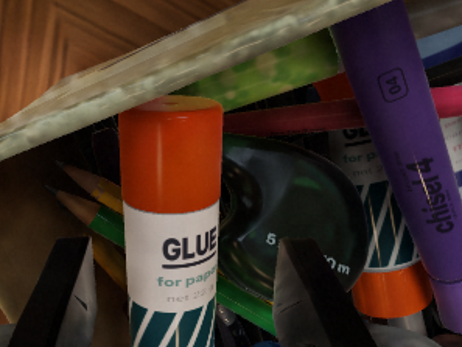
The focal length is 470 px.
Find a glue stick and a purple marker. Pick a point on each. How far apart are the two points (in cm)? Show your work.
Glue stick: at (168, 301), depth ≈ 12.6 cm
Purple marker: at (388, 100), depth ≈ 12.2 cm
Offset across the image ≈ 7.9 cm
Depth offset = 12.6 - 12.2 = 0.4 cm
Distance = √(offset across the image² + depth offset²) = √(7.9² + 0.4²) = 7.9 cm
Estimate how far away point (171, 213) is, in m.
0.12
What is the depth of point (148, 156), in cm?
11.2
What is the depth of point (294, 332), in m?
0.08
